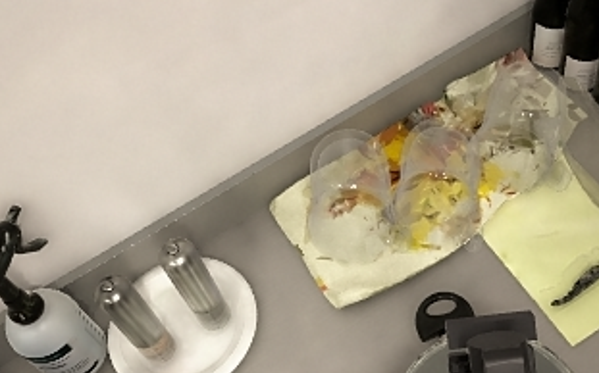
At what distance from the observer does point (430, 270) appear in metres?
1.23

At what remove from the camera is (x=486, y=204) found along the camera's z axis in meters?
1.27

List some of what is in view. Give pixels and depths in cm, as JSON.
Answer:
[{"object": "clear cup", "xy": [349, 179], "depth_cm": 109.6}, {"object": "yellow paper", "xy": [567, 231], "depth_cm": 122.5}]

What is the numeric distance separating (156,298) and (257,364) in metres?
0.20

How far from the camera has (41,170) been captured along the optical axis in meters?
1.06

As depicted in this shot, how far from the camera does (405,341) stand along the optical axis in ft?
3.87

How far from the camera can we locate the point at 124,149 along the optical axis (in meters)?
1.11

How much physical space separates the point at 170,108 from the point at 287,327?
37.6 cm

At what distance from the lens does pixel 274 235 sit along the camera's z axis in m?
1.32

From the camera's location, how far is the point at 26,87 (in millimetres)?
960

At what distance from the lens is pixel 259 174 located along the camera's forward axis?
127.9 cm

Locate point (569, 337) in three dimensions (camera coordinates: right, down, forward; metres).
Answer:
(0.392, 0.219, 1.133)

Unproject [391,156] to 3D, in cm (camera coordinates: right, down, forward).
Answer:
(15.9, -5.0, 135.1)
